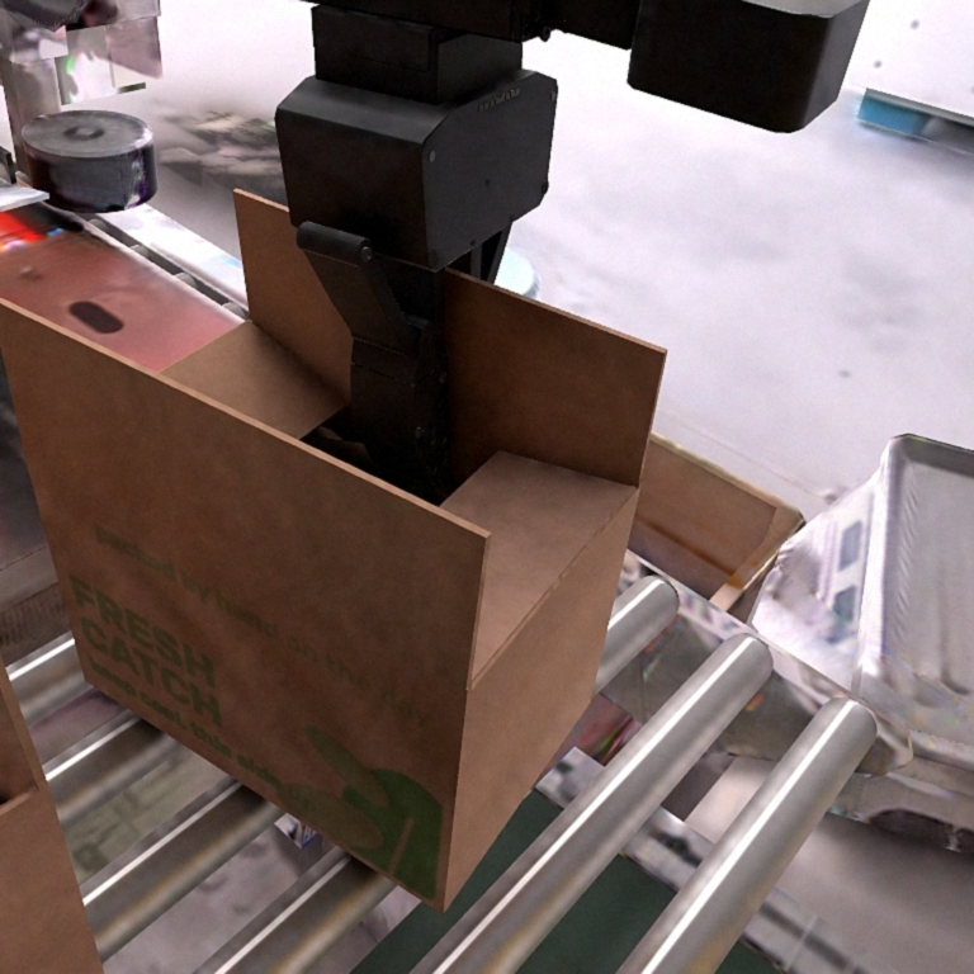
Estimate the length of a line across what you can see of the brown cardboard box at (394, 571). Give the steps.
Actual span ≈ 21.4 cm
Edges: (19, 431), (602, 649)
Span in pixels = √((602 − 19)² + (649 − 431)²) = 622 px
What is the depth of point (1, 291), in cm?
52.5
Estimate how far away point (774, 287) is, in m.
2.00
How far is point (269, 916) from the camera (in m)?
0.35
